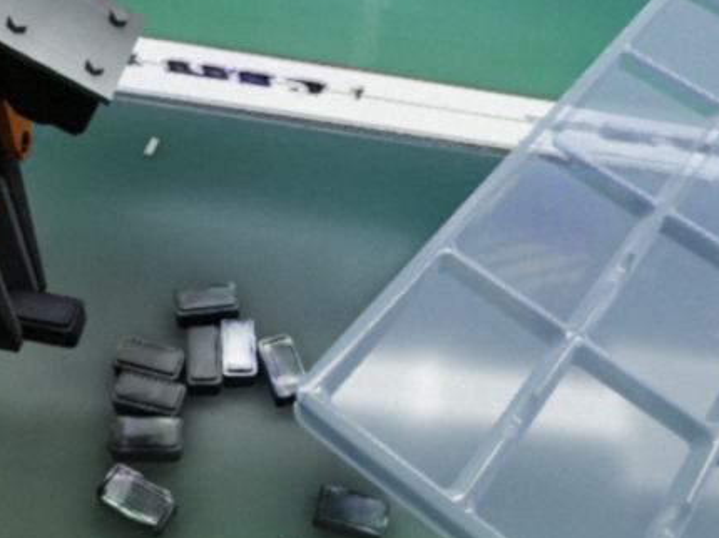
What's the distance to the surface at (268, 184) from the camera position in inches? Digits only. -> 14.9
What's the distance to the black block at (50, 326) from the camera position in inches? Digits only. -> 9.9
What's the distance to the small rectangular block at (139, 498) from the camera position in inches? Digits only. -> 10.5
